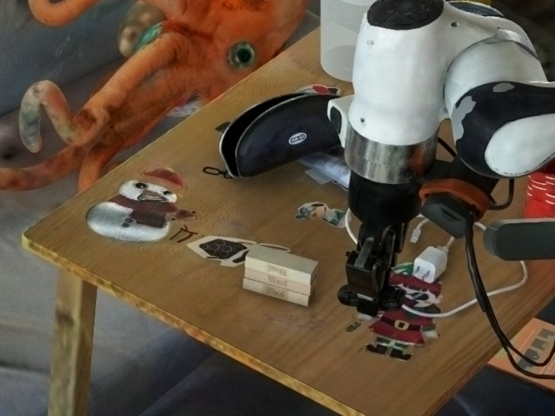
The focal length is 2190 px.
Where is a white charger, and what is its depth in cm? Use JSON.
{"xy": [436, 258], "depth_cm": 238.9}
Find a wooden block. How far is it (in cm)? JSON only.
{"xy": [260, 257], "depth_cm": 233.6}
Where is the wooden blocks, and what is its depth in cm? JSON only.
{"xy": [294, 285], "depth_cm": 233.6}
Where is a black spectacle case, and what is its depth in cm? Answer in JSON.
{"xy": [269, 135], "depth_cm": 248.1}
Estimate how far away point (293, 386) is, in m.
2.255
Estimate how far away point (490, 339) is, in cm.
232.6
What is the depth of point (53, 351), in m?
2.516
